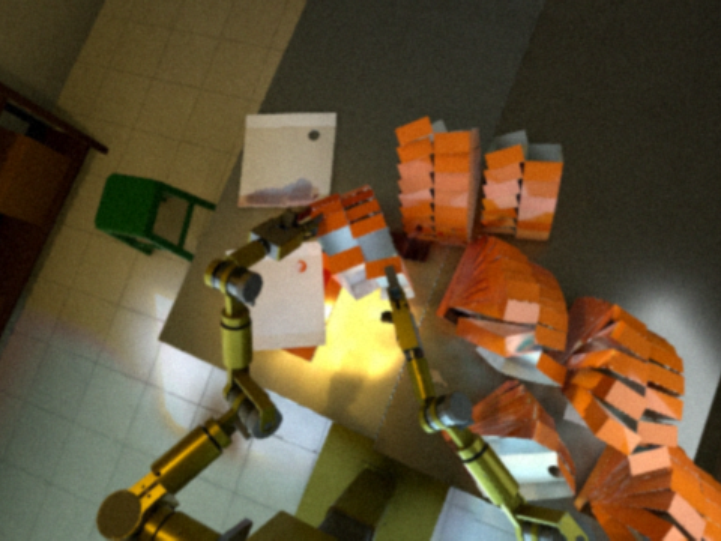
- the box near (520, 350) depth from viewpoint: 1.2 m.
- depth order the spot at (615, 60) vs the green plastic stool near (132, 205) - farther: The green plastic stool near (132, 205).
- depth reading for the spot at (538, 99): 1.6 m.
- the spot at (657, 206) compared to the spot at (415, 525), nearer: The spot at (657, 206).
